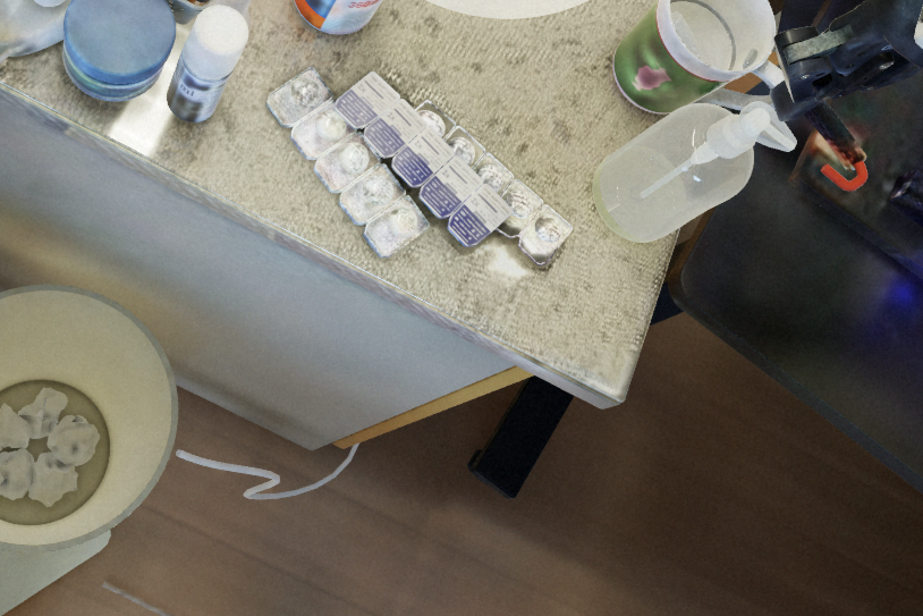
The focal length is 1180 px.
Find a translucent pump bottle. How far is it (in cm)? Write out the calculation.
Position in the image: (653, 203)
Edges: (646, 130), (696, 216)
Apparent size = sqrt((696 - 646)^2 + (216 - 130)^2) = 99 px
Actual size ≈ 7.1 cm
Depth = focal length * actual size / apparent size = 1180 * 7.1 / 99 = 84.6 cm
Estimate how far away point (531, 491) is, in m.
1.749
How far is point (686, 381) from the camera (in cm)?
188.9
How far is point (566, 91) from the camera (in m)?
0.942
